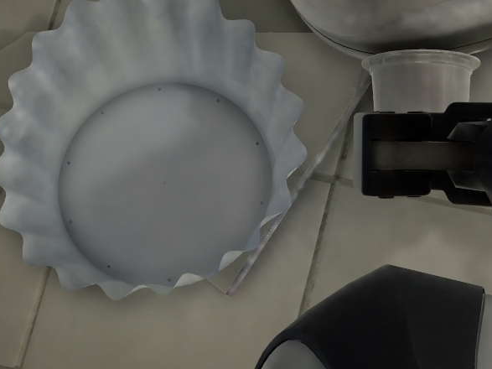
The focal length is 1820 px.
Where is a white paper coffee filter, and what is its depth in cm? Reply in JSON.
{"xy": [147, 86], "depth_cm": 79.5}
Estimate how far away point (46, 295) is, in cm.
77.1
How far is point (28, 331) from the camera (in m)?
0.767
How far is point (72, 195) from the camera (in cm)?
78.2
